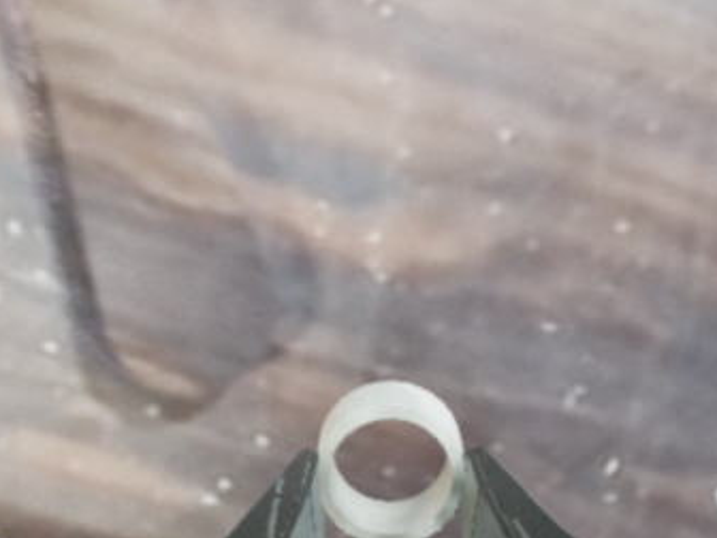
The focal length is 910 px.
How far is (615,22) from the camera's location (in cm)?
15.5

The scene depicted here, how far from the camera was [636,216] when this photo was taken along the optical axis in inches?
6.44

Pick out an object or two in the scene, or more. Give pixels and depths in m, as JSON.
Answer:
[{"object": "pipe ring", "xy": [355, 507], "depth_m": 0.132}]

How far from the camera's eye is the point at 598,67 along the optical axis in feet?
0.516

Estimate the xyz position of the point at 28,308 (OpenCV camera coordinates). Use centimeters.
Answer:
(-6.2, 0.7, 17.1)

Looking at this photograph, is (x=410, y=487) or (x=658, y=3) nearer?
(x=658, y=3)

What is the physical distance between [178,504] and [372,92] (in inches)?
3.49

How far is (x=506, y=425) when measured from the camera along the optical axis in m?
0.174

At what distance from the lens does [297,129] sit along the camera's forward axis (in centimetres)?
16.2

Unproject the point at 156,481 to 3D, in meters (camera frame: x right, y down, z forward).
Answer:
(-0.039, 0.041, 0.179)

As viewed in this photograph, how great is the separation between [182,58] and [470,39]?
0.051 metres

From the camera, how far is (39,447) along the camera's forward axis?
178 mm

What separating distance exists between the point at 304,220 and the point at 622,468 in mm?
78

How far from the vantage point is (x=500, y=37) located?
0.157 metres

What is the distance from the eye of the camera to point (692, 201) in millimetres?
162

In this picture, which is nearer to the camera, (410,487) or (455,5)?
(455,5)

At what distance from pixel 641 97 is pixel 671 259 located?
3.0 centimetres
